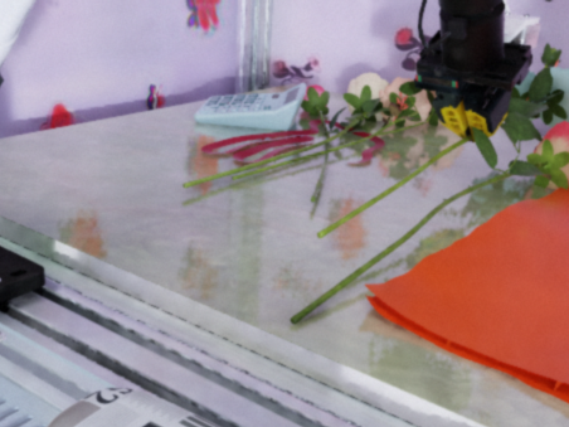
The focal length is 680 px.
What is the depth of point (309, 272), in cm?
51.8
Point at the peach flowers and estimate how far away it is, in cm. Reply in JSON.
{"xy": [402, 95], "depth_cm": 93.7}
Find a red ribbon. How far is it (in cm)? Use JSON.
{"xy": [316, 122], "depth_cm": 94.0}
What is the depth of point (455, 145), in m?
0.679
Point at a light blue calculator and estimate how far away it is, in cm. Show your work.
Pixel: (276, 112)
Opposite edges: (196, 121), (300, 106)
Size in the image = sqrt((300 - 196)^2 + (121 - 106)^2) = 105 px
Real size: about 13.7 cm
Depth = focal length * real size / size in the image = 680 * 13.7 / 105 = 88.7 cm
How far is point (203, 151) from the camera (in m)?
0.769
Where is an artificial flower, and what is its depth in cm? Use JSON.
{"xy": [567, 141], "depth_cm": 72.7}
